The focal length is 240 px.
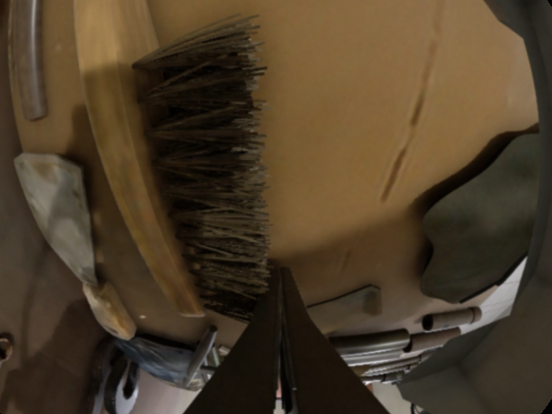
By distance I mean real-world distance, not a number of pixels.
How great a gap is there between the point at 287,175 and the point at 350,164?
2.2 cm

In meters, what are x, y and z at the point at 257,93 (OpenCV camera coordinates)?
(-0.005, -0.034, 0.065)

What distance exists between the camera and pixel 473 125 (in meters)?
0.066

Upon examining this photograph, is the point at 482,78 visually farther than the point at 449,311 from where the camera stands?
No

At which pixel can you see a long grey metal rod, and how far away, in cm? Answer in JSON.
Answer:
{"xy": [36, 95], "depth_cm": 5.1}

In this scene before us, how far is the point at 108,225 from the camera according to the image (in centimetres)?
9.6

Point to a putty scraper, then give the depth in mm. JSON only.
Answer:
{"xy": [61, 227], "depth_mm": 87}

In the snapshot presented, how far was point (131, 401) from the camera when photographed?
140mm

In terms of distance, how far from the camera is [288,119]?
7.0 centimetres

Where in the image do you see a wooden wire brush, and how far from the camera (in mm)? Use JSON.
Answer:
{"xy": [179, 265], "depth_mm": 73}

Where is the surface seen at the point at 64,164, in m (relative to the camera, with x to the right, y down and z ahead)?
(-0.086, -0.017, 0.067)

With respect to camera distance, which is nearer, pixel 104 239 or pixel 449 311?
pixel 104 239

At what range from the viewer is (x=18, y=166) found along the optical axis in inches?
2.59

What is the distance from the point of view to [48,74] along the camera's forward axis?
0.051 metres

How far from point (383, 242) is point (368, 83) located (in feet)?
0.231

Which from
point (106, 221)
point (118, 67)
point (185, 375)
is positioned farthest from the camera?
point (185, 375)

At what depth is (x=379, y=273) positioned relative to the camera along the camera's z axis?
0.115 meters

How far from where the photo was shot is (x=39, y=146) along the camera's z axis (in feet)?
0.224

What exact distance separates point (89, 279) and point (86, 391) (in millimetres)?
134

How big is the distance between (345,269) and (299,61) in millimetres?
95
